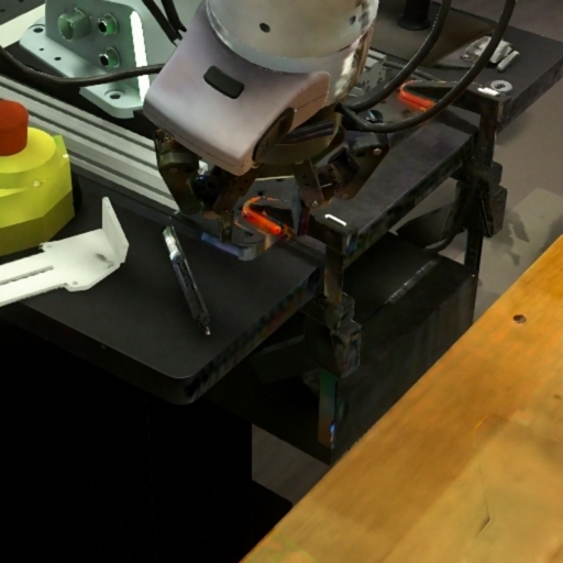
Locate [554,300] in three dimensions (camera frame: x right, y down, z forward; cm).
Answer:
(19.3, 1.4, 102.1)

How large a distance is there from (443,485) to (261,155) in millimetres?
259

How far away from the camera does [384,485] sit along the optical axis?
2.869 ft

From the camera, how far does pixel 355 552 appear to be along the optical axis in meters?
0.832

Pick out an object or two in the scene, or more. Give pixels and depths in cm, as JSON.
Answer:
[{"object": "white bracket", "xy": [81, 260], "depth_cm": 107.9}, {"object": "pen", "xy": [175, 245], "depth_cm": 108.3}]

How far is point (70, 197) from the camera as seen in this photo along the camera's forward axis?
1.118m

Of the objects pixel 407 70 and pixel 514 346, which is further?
pixel 514 346

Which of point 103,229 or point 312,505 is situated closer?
point 312,505

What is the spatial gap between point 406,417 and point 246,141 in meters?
0.277

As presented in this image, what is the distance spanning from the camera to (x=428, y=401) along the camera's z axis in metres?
0.935

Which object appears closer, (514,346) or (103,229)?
(514,346)

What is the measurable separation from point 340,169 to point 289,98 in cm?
17.4

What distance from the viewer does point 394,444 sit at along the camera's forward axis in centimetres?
90.3

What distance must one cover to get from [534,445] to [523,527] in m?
0.070

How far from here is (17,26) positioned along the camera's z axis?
1301 mm

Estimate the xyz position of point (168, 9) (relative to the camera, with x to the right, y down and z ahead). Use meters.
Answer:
(-0.059, -0.143, 0.759)

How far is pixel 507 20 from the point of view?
2.354 ft

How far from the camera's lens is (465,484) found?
87.6 centimetres
